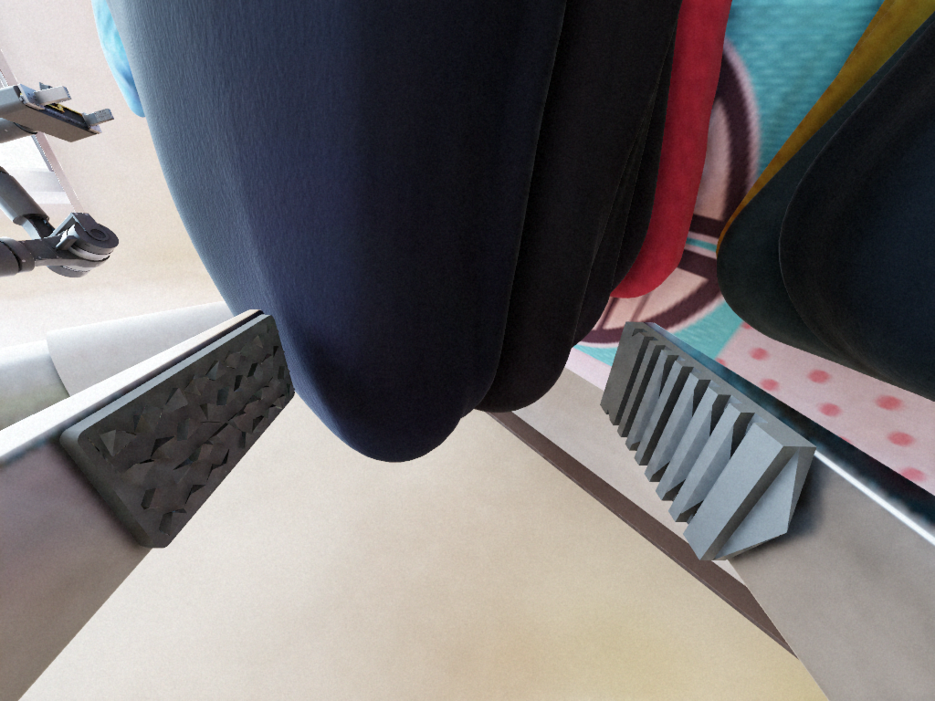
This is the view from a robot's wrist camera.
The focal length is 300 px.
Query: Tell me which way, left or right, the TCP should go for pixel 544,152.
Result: right
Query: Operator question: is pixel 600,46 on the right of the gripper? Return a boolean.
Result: true
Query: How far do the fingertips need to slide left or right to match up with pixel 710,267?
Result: 0.141 metres to the right
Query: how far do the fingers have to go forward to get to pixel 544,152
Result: 0.015 metres
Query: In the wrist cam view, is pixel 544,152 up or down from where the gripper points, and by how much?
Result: 0.044 metres up
